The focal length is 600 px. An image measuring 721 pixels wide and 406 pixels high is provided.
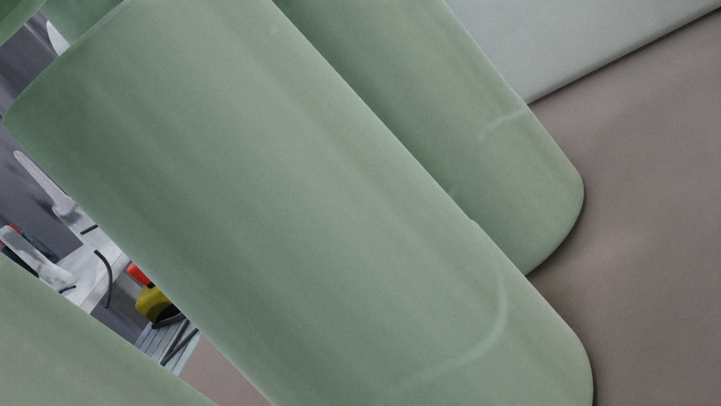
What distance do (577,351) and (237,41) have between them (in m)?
0.132

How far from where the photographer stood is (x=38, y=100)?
11.9 cm

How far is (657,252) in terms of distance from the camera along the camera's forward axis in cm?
20.5

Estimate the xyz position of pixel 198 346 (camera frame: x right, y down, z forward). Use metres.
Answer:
(-0.107, 0.094, 0.397)

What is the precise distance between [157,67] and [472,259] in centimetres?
9.0

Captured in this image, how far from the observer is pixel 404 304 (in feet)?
0.469

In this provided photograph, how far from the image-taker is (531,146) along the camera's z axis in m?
0.233

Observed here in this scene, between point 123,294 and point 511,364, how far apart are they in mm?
1250

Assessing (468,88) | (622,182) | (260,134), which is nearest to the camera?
(260,134)

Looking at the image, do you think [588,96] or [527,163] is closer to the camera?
[527,163]

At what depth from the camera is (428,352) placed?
0.146 metres

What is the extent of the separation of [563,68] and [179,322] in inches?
28.69

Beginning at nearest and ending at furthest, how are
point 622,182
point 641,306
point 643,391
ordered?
point 643,391
point 641,306
point 622,182

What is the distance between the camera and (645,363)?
0.580 ft

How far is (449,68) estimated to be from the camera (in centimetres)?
21.5

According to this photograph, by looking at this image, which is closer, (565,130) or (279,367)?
(279,367)

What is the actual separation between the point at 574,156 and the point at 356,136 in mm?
170

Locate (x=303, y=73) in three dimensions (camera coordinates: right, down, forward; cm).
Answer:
(-1.3, -2.9, 13.7)

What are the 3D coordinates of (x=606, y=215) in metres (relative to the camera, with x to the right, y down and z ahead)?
(0.096, 0.005, 0.236)

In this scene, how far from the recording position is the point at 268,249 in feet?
0.432

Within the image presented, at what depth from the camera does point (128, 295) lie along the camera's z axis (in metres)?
1.274

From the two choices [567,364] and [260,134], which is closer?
[260,134]
